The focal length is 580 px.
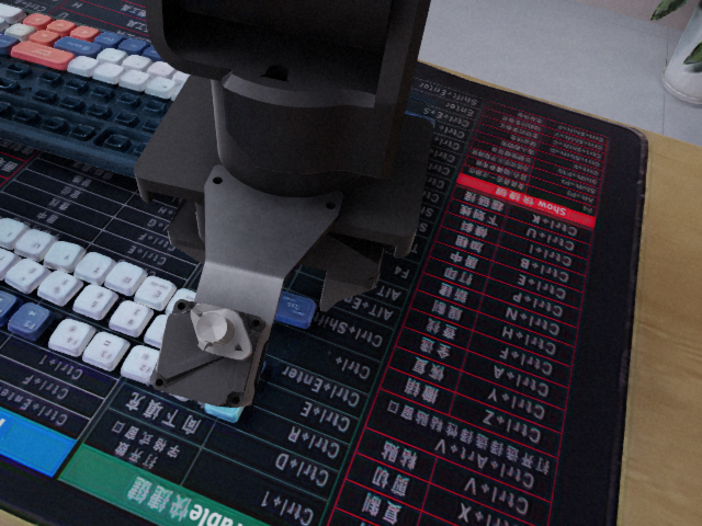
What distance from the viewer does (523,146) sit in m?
0.422

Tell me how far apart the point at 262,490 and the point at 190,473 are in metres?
0.034

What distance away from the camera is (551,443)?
288 millimetres

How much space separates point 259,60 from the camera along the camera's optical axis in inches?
6.53

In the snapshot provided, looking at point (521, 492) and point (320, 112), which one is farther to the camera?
point (521, 492)

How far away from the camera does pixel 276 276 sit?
0.586 ft

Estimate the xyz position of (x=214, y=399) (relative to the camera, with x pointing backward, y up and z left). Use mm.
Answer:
(-151, -36, 36)

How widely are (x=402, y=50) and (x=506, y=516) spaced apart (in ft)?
0.700

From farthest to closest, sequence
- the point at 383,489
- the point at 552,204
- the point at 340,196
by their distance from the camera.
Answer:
the point at 552,204
the point at 383,489
the point at 340,196

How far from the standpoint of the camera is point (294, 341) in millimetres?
308

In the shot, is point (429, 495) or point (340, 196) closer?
point (340, 196)

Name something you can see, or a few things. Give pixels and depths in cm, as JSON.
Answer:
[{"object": "keycap", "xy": [24, 273], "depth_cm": 30.4}]

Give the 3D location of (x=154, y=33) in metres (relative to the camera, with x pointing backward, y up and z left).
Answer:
(-0.160, 0.064, 0.055)

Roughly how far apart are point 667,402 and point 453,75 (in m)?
0.289

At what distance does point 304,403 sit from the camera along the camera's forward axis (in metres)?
0.287

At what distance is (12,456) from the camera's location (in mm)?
259

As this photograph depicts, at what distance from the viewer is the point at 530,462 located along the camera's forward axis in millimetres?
280
